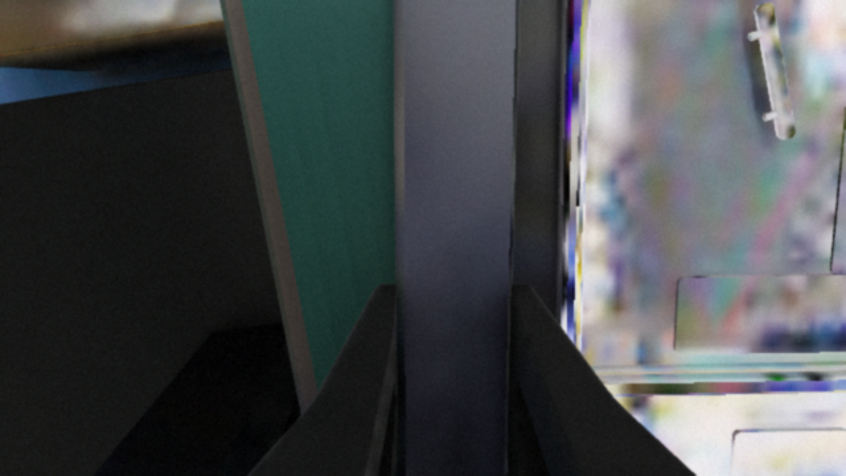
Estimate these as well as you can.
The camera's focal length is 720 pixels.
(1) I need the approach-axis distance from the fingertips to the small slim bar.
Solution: 12 millimeters
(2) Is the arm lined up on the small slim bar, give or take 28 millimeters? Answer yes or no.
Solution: no
